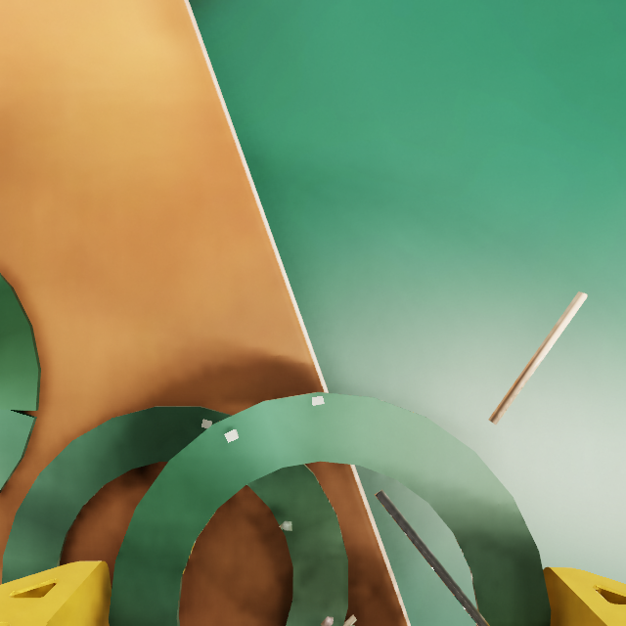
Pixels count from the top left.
Give the depth of the spot at pixel [259, 576] relative to the camera. 111 mm
What is the distance between the camera and the flat green ring at pixel [479, 511]? 86 mm
Please determine how far apart the flat green ring at pixel [479, 511] and the spot at pixel [281, 49] are. 156 mm
From this vantage point, how far off is the spot at pixel [119, 254]? 115 mm
How much distance separates the camera from the spot at pixel [30, 577]? 83 mm
The spot at pixel [30, 577] and the spot at pixel [336, 296]: distance? 116 mm
